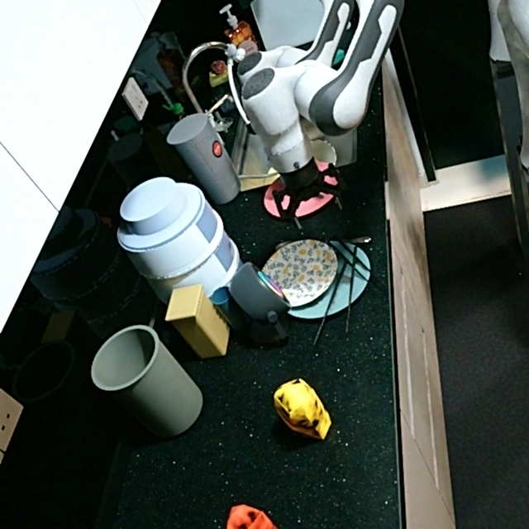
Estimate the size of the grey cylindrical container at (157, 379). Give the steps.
Actual size ≈ 25.8 cm
Edges: (107, 340), (192, 424)
Apparent size = √((192 − 107)² + (424 − 340)²) = 120 px
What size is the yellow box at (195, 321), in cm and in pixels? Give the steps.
Actual size ≈ 18.9 cm
Edges: (175, 289), (218, 356)
Apparent size = √((218 − 175)² + (356 − 289)²) = 80 px
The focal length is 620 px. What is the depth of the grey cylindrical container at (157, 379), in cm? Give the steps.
Distance = focal length × actual size / apparent size = 620 × 25.8 / 120 = 133.3 cm
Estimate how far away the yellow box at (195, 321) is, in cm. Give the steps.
Distance = focal length × actual size / apparent size = 620 × 18.9 / 80 = 146.5 cm
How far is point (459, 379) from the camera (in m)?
2.119
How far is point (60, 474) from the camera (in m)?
1.164
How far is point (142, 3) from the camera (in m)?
1.070
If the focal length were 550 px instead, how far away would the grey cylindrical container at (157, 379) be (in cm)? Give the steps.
Distance = focal length × actual size / apparent size = 550 × 25.8 / 120 = 118.2 cm
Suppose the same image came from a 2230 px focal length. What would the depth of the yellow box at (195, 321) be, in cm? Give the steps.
Distance = focal length × actual size / apparent size = 2230 × 18.9 / 80 = 526.8 cm
